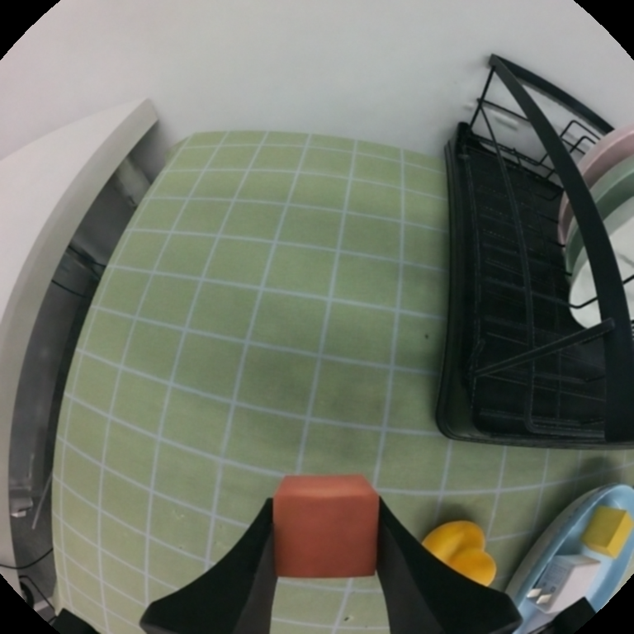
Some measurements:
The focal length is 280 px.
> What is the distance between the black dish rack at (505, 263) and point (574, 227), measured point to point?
6.8cm
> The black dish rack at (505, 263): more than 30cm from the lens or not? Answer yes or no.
No
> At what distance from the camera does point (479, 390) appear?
15.5cm
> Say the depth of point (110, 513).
13.2cm
